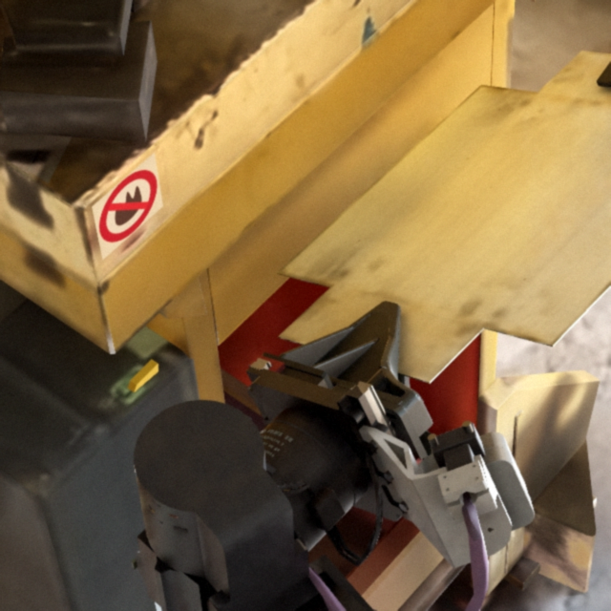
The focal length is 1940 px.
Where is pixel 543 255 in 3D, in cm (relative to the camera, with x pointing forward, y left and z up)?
(100.9, -12.4, 2.6)

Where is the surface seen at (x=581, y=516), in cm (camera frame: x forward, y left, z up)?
(172.4, -24.5, -18.8)

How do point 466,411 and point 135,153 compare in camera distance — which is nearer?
point 135,153

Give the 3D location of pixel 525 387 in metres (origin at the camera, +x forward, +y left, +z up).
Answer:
(1.570, -0.178, -0.066)

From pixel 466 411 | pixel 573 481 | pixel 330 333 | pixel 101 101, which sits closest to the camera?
pixel 101 101

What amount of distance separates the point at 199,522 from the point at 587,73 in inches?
17.47

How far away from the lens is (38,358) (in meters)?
1.13

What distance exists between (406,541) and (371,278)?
1.761ft

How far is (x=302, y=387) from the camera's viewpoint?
0.94m

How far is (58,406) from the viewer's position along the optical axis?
1.10 metres

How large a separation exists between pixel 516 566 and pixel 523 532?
4.5 cm

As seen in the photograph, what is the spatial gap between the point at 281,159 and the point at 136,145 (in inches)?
4.88

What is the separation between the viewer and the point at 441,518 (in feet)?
2.90

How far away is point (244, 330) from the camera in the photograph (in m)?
1.75

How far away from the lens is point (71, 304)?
1.00 metres

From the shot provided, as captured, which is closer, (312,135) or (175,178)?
(175,178)

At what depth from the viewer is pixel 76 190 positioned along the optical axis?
0.92 m

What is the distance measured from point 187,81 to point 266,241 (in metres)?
0.18

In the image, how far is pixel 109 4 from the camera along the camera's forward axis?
92.6 cm

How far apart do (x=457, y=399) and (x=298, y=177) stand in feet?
1.78

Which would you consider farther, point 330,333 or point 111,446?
point 111,446

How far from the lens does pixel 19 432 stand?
43.12 inches

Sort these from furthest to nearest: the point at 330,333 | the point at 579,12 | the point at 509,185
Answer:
1. the point at 579,12
2. the point at 509,185
3. the point at 330,333
